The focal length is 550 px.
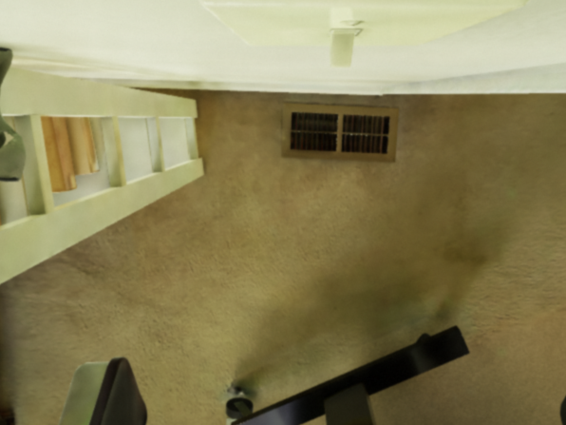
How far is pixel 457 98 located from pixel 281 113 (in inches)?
16.95

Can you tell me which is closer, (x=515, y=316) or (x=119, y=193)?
(x=119, y=193)

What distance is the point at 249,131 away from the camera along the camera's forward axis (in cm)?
137.3

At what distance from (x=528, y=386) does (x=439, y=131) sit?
28.89 inches

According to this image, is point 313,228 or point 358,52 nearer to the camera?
point 358,52

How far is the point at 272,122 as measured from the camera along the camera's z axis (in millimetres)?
1366

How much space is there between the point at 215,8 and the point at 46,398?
1640mm

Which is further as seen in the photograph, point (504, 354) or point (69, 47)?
point (504, 354)

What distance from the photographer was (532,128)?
1.339 m

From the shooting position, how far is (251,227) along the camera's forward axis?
1.421 m

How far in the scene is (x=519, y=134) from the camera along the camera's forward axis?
4.408 feet

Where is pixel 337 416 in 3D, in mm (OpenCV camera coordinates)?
(121, 452, 1226)

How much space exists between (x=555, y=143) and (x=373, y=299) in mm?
600

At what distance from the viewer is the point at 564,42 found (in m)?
0.245

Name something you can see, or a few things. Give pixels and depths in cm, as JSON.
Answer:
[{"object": "light switch toggle", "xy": [345, 41], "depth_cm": 18.7}, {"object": "book", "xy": [81, 128], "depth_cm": 75.2}]

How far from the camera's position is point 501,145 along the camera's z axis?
1351 mm

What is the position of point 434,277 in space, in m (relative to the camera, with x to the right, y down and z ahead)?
(0.393, 0.168, 1.425)

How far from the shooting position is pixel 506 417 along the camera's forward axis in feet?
4.903
